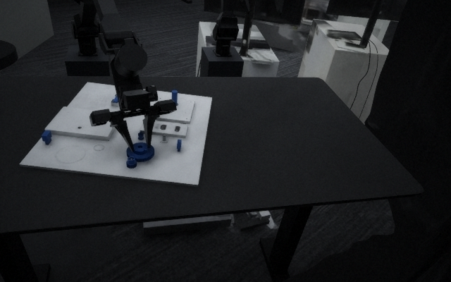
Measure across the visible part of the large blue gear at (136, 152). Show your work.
Actual size ≈ 6.1 cm
Edge pixels: (126, 152), (154, 152)
Apparent size = 154 − 126 = 28 px
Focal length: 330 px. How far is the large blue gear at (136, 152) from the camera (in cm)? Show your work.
Distance from the camera = focal length × actual size ÷ apparent size = 330 × 6.1 ÷ 28 = 71.9 cm
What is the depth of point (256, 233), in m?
1.57
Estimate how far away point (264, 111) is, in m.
1.01
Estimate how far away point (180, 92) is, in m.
1.04
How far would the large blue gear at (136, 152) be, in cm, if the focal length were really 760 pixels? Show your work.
Distance from the camera = focal length × actual size ÷ apparent size = 760 × 6.1 ÷ 28 = 165.6 cm
